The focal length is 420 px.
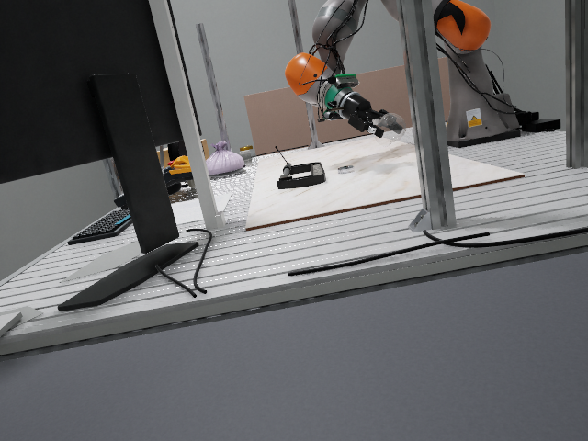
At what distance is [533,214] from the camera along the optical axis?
26.31 inches

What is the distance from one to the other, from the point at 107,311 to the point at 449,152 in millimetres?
1110

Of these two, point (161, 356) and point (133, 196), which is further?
point (133, 196)

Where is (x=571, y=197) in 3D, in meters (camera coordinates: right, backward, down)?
(0.473, -0.711, -0.040)

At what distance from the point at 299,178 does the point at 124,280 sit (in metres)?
0.616

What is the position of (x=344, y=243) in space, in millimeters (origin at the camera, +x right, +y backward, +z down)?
(84, -696, 38)

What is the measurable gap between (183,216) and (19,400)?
0.717m

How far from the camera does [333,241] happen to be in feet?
2.344

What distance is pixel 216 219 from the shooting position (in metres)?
0.933

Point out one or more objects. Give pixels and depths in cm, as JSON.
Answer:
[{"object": "flat grey sheet", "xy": [108, 258], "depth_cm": 85.8}, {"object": "post", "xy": [172, 67], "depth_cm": 85.0}, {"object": "purple bag", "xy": [219, 161], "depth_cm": 169.0}]

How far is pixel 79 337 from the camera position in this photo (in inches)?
23.48

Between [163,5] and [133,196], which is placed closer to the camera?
[133,196]

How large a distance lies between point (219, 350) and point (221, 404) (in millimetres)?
89

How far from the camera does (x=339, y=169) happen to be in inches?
49.67

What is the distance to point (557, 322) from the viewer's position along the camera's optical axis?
1.262 feet

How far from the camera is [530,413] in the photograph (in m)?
0.291

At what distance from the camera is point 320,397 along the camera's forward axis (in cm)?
34.6

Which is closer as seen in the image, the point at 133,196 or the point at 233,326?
the point at 233,326
